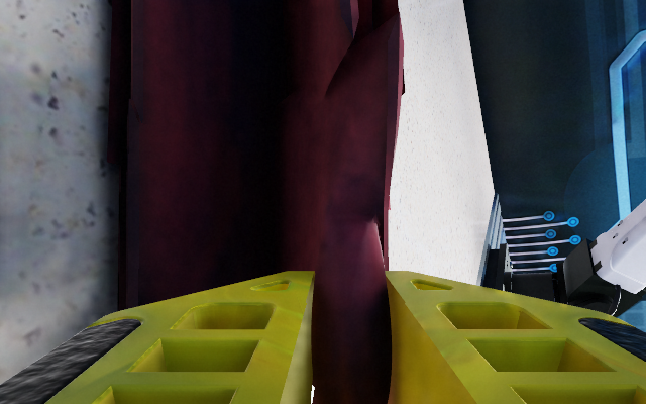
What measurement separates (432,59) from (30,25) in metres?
0.44

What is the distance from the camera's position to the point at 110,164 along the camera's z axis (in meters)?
0.12

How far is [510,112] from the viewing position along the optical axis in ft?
2.79

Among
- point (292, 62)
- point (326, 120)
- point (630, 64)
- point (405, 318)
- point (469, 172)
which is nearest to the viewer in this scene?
point (405, 318)

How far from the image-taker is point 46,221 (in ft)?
0.33

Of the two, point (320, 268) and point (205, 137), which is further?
point (205, 137)

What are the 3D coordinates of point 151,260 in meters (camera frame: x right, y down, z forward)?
(-0.040, 0.014, 0.109)

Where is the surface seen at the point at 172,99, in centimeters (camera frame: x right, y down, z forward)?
(-3.8, -2.6, 11.8)

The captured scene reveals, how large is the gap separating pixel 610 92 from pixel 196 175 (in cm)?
85.4

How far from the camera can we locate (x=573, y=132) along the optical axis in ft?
2.70

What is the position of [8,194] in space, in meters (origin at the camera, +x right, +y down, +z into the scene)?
(-0.063, -0.002, 0.093)

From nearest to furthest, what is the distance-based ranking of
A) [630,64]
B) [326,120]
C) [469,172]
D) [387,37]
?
[387,37], [326,120], [469,172], [630,64]

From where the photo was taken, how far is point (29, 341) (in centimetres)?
9.4

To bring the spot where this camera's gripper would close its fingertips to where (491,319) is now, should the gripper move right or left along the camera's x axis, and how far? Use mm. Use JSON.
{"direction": "right", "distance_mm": 19}

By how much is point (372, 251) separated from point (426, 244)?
312 millimetres

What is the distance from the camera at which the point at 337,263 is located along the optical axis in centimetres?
7.5

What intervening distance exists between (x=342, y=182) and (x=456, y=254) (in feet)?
1.37

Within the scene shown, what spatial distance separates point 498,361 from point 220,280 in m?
0.09

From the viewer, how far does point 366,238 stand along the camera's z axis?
0.08 m

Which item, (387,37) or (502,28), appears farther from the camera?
(502,28)

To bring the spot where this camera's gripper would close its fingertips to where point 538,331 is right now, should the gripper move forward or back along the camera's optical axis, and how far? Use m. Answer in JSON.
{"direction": "back", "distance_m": 0.035}

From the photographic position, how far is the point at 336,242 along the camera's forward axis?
78mm

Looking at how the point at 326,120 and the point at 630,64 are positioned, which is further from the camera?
the point at 630,64

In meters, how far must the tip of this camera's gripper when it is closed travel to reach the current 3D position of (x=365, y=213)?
0.02

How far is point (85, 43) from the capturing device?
0.11m

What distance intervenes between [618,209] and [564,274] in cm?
33.5

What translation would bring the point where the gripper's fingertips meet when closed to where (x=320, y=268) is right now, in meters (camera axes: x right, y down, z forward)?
(-0.005, -0.007, -0.011)
